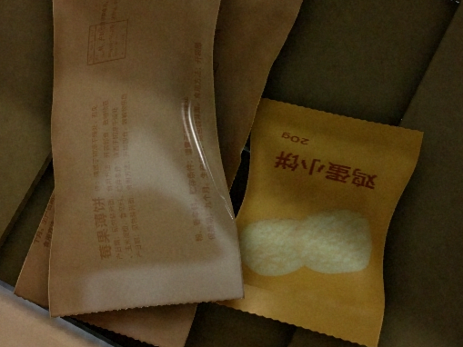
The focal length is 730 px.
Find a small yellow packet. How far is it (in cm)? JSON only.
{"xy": [317, 283], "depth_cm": 22.0}
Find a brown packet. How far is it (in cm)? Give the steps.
Position in the image: (116, 83)
Opposite edges: (52, 153), (218, 141)
Span in pixels = √((218 - 52)² + (153 - 141)²) = 166 px
True span ≈ 5.2 cm
Distance = focal length · true span / span in pixels = 730 · 5.2 / 166 = 22.9 cm
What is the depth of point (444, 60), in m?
0.242
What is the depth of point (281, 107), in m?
0.244
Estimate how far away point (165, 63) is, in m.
0.221
